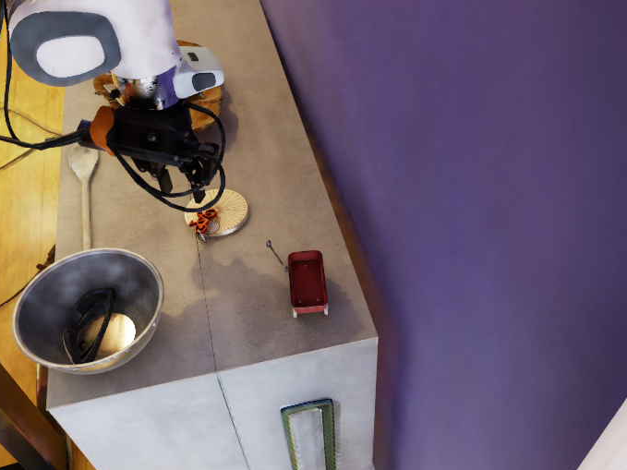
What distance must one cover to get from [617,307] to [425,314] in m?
0.381

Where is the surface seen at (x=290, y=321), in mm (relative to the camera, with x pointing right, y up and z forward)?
(-32, -121, 862)

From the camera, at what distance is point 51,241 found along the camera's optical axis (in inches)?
80.80

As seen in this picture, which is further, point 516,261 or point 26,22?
point 26,22

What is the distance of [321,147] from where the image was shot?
114.9cm

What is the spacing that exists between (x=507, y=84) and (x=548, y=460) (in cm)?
28.5

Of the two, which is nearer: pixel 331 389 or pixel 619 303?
pixel 619 303

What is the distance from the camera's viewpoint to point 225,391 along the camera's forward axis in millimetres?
853

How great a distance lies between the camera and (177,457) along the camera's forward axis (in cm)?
96.1

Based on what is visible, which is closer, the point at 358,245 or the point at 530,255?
the point at 530,255

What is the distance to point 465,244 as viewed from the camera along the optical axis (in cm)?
55.4

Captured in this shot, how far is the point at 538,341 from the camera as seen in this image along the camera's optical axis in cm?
45.4

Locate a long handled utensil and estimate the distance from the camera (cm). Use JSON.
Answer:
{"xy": [81, 168], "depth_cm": 110.4}

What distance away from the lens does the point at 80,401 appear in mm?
793

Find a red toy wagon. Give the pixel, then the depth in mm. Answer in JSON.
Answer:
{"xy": [312, 269], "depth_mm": 892}

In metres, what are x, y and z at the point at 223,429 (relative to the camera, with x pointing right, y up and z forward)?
(-0.136, -0.296, 0.930)

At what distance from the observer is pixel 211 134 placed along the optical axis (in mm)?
1161

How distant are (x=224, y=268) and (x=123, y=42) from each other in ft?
1.190

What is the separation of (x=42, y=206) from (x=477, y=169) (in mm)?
1990
